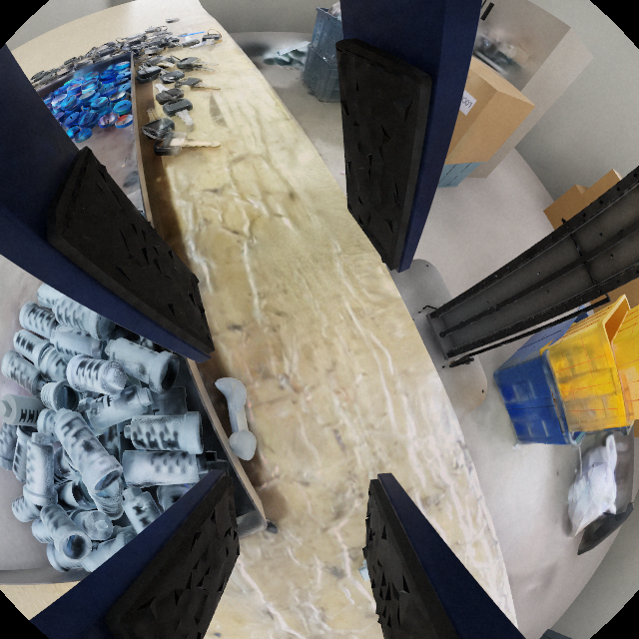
depth to the yellow plastic crate at pixel (590, 340) - 718 mm
depth to the spot at (569, 383) - 834 mm
depth to the spot at (416, 145) - 37 mm
depth to the spot at (213, 38) - 240 mm
depth to the spot at (159, 474) - 87 mm
depth to the spot at (624, 307) - 821 mm
lens-to-spot at (619, 359) distance - 623 mm
